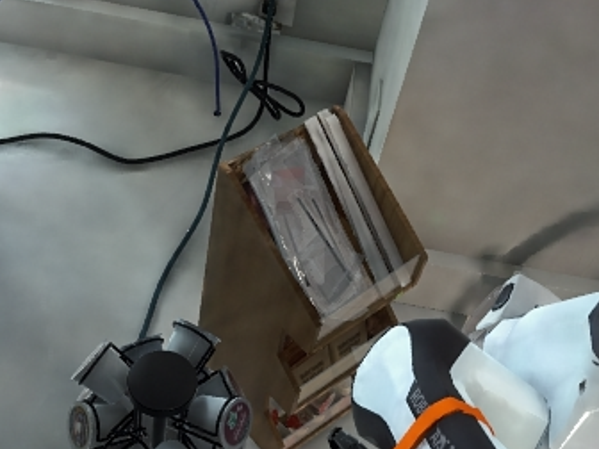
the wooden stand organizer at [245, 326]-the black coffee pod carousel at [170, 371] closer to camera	The black coffee pod carousel
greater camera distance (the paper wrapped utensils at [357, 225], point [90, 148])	Point [90, 148]
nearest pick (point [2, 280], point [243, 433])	Point [243, 433]
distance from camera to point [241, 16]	150.5 cm
